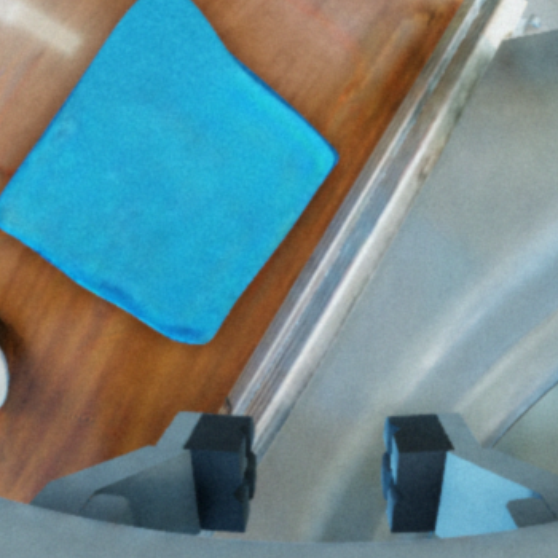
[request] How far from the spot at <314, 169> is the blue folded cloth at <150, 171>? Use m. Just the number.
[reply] 0.072
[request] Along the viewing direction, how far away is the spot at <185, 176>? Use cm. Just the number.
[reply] 18.0
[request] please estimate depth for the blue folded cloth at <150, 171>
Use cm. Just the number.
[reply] 17.4
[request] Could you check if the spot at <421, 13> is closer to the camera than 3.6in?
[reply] No
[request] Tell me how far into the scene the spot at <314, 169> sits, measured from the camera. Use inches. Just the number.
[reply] 7.9
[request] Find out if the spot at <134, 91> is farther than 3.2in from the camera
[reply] Yes
